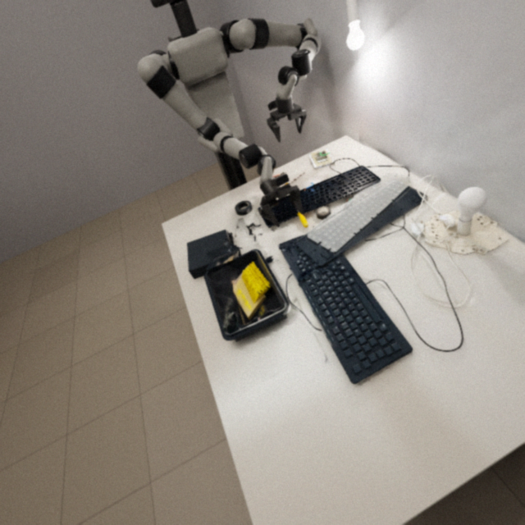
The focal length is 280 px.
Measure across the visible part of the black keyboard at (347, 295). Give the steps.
True size ≈ 15.8 cm
Opposite edges: (314, 315), (366, 285)
Apparent size = √((366 − 314)² + (315 − 285)²) = 60 px
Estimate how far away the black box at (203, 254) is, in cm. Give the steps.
True size ≈ 17.3 cm
Opposite edges: (187, 263), (232, 239)
Apparent size = √((232 − 187)² + (263 − 239)²) = 51 px
Distance = focal length × true size ÷ apparent size = 280 × 17.3 ÷ 51 = 95.0 cm
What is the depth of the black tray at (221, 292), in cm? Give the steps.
True size ≈ 18.7 cm
Opposite edges: (214, 310), (277, 280)
Apparent size = √((277 − 214)² + (310 − 280)²) = 70 px
Distance = focal length × true size ÷ apparent size = 280 × 18.7 ÷ 70 = 74.8 cm
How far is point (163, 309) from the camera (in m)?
1.844
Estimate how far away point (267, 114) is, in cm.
224.1
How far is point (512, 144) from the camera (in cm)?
65.0
